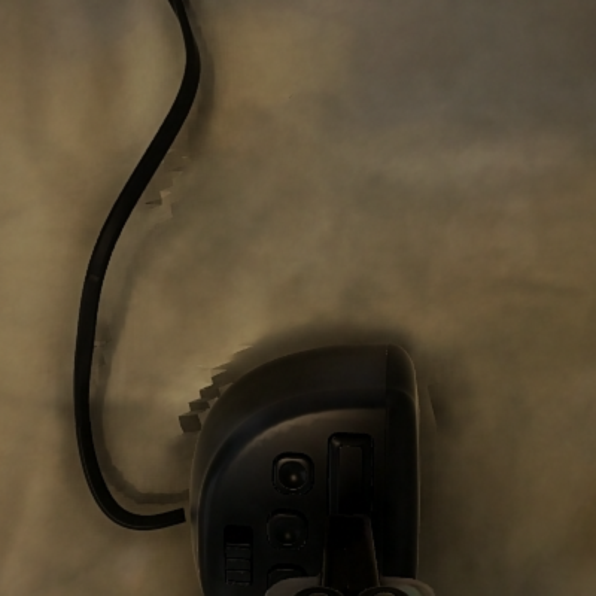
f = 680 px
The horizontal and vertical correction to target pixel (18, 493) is four inches to the left and zero inches up.
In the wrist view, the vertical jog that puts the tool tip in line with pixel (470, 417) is one inch up.
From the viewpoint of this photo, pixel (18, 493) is eight inches away.
